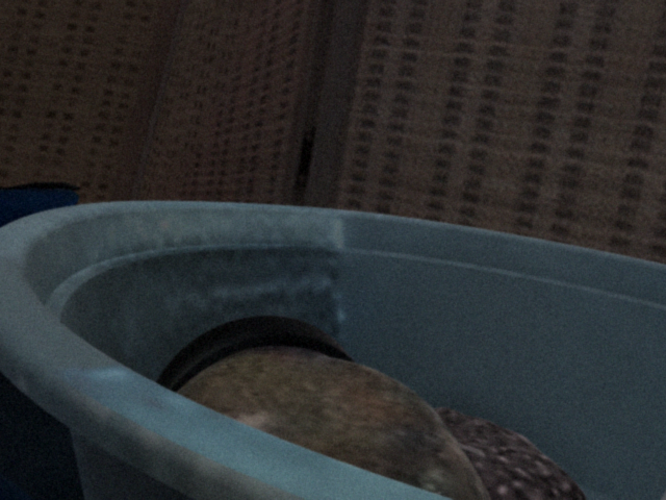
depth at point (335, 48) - 577 millimetres
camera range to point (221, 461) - 76 millimetres
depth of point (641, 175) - 487 millimetres
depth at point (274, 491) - 72 millimetres
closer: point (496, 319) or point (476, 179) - point (496, 319)
